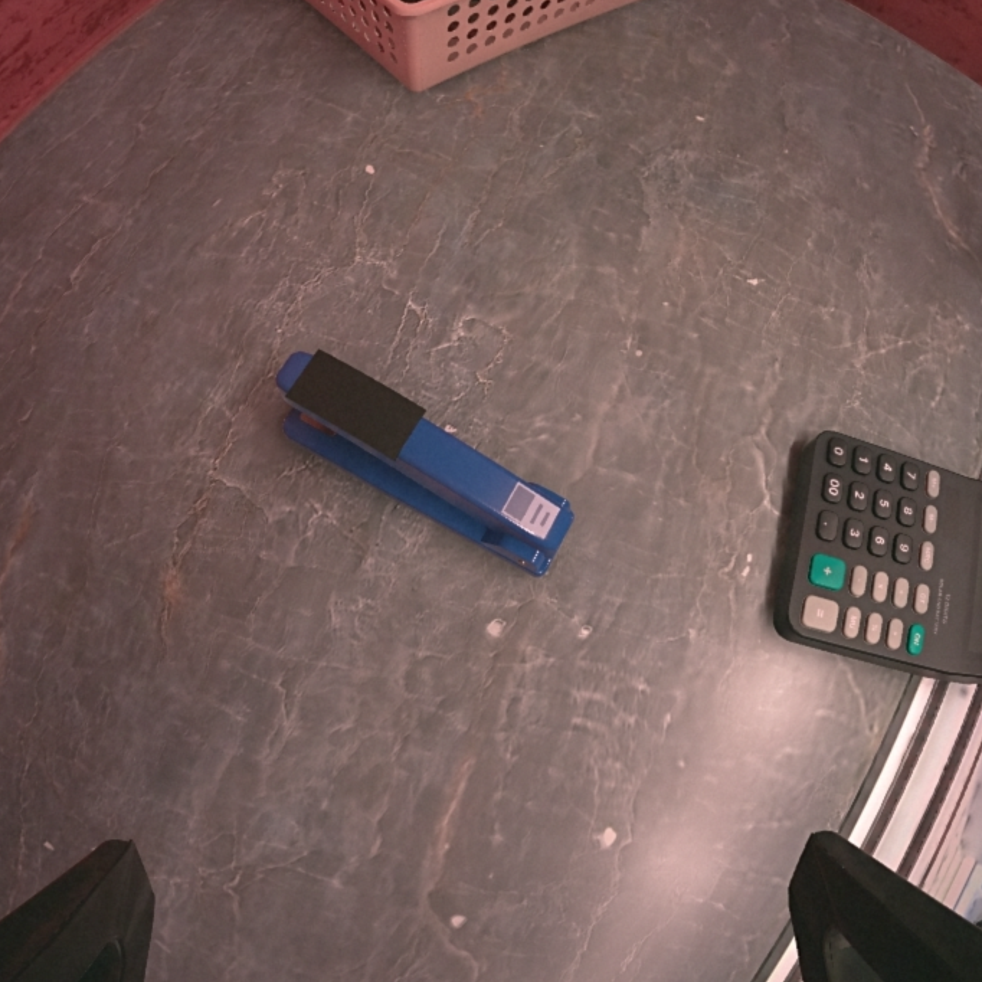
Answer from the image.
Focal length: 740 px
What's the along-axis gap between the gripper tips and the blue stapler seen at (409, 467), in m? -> Approximately 0.243 m
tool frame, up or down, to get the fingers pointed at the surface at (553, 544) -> Down
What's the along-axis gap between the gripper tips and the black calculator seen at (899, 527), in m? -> Approximately 0.248 m
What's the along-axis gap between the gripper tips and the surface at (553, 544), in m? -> Approximately 0.233 m
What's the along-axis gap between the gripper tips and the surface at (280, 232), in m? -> Approximately 0.377 m
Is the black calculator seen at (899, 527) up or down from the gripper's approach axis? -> Down
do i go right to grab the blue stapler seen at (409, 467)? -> No
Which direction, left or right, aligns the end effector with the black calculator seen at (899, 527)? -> Right
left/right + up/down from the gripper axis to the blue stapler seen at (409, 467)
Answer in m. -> Left: 0.025 m; down: 0.028 m
